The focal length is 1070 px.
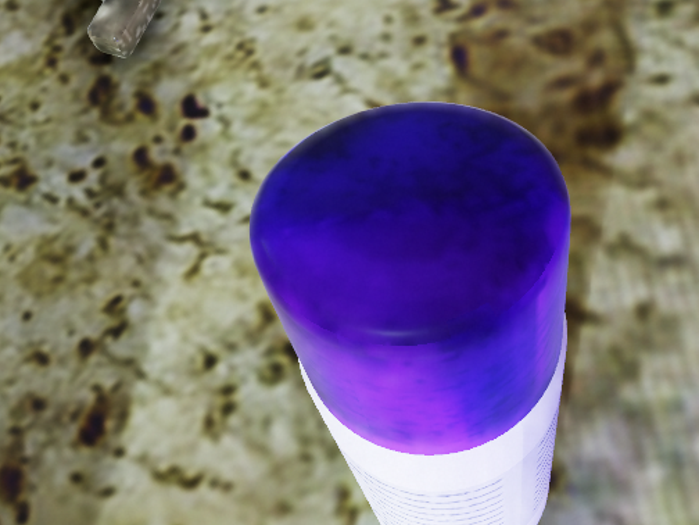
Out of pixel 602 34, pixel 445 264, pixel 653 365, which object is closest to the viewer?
pixel 445 264

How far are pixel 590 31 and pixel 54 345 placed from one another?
0.141 meters

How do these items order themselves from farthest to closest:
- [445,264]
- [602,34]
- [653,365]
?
[602,34], [653,365], [445,264]

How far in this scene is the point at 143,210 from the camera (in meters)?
0.249

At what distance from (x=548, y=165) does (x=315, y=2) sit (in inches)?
6.68

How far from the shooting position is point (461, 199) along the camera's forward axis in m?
0.103

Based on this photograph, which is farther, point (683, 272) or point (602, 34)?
point (602, 34)

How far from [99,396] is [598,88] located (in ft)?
0.426

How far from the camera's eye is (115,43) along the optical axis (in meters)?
0.259

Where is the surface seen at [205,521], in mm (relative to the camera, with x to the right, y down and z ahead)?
(-29, 52, 217)

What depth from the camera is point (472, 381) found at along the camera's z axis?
0.357 ft

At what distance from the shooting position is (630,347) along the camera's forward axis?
216mm

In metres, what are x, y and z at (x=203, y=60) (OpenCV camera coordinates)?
(-0.036, -0.049, 0.263)

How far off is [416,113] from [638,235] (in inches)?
4.86

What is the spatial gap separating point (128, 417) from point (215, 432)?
0.78 inches

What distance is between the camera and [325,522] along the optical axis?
21.3 centimetres

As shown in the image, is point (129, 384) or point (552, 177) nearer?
point (552, 177)

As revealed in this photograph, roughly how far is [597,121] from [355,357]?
151 mm

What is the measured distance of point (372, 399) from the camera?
11.4 centimetres

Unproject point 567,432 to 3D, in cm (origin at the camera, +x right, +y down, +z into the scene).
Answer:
(4.3, 3.4, 21.2)

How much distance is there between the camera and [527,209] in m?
0.101

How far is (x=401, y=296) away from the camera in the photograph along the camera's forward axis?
99 millimetres

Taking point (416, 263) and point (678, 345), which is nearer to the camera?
point (416, 263)
